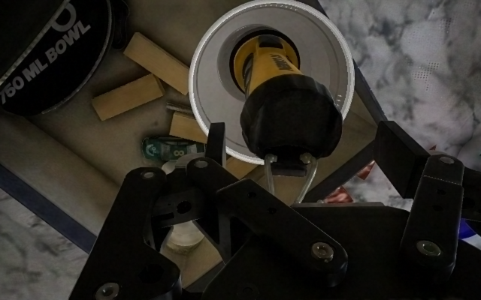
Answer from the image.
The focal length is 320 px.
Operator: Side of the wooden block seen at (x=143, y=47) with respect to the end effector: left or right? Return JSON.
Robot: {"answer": "left"}
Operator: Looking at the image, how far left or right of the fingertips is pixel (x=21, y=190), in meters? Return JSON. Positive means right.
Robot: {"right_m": -0.221}
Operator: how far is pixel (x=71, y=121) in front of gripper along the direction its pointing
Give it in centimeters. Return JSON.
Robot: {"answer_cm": 18.3}
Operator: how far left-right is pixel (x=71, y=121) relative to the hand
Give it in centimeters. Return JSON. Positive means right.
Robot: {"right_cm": -21.9}
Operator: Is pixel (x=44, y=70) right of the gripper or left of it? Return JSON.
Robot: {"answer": "left"}
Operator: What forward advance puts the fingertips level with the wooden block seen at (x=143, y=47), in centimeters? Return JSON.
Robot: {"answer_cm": 18.1}
